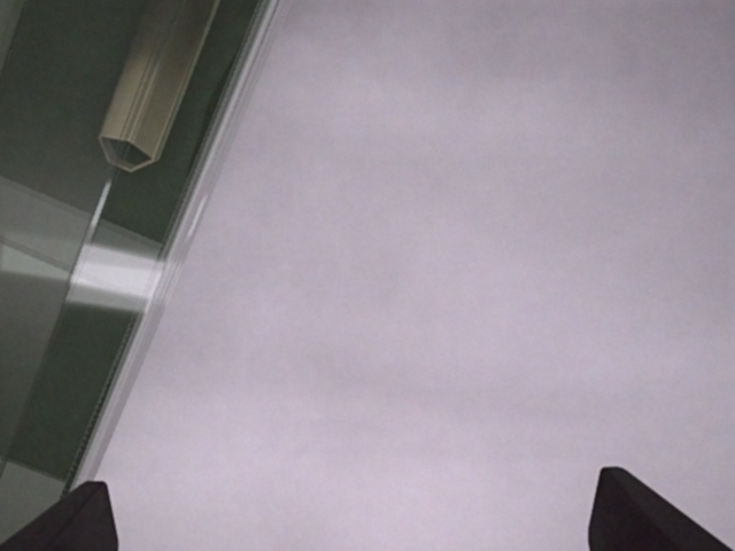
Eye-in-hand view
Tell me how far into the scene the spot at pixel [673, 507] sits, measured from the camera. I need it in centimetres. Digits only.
9.3
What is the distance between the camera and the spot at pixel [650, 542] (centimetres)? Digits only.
8.9
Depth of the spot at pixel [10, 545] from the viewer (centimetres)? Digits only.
8.8
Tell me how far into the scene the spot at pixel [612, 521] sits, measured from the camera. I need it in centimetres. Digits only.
10.2
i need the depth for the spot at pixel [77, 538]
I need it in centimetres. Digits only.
9.7
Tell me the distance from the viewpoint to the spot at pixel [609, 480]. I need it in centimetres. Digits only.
10.4
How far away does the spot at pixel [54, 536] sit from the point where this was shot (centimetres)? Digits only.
9.0
